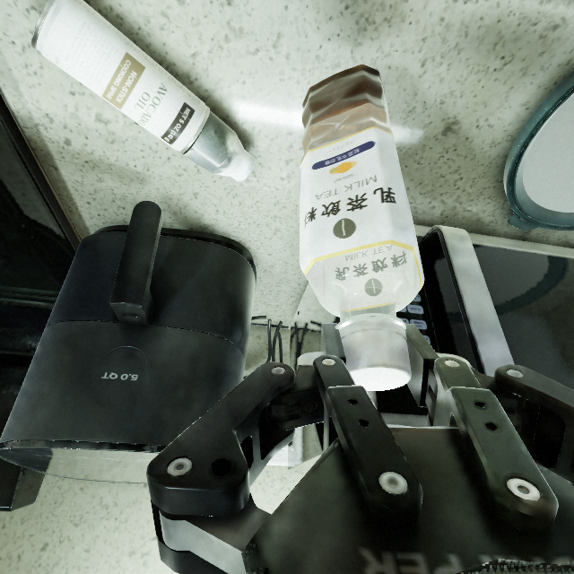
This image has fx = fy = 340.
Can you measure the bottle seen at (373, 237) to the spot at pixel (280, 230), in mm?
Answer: 340 mm
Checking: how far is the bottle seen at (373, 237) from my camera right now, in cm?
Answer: 15.4 cm
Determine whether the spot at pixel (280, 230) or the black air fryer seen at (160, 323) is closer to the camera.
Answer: the black air fryer seen at (160, 323)
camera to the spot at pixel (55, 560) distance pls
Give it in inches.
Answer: 19.3 in
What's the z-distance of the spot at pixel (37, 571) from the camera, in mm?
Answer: 481 mm
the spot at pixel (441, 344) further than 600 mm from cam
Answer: no
